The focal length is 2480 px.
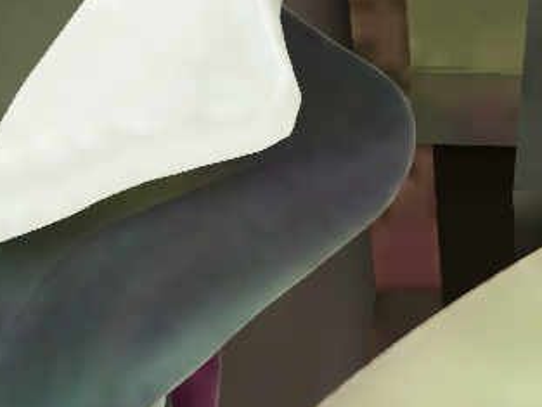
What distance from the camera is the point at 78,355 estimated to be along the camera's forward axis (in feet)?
1.461

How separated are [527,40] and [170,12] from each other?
0.366 m

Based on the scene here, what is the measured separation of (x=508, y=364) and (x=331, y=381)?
759mm

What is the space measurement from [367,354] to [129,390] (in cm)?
119.5

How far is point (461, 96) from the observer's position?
140.4 centimetres

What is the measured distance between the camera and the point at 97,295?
44.7cm

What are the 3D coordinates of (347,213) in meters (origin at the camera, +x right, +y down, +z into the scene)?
(0.016, 0.002, 0.509)

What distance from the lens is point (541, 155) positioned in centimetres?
76.9

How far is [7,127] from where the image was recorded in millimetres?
419

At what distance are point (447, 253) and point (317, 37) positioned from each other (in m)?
1.097

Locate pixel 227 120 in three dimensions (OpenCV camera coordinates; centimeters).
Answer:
(-0.8, -1.5, 45.2)

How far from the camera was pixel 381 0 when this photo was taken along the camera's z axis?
1.493 m

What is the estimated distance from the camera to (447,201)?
5.204 ft

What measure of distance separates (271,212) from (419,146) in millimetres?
1104

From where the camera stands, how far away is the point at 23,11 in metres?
0.316

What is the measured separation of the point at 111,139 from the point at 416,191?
1.191 metres

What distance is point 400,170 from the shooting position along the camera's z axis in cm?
52.2

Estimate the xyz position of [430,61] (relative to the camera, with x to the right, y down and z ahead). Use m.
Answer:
(0.089, -0.080, 1.393)
